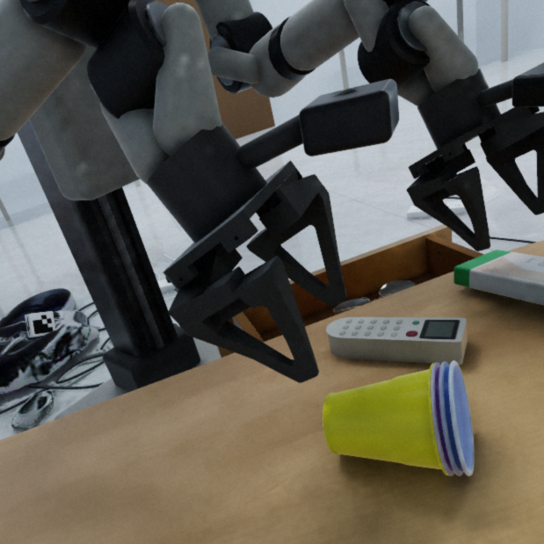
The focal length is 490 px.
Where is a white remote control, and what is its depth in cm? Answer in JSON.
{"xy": [414, 347], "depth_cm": 43.0}
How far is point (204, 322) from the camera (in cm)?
26.7
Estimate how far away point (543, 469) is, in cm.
31.1
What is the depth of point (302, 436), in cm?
39.8
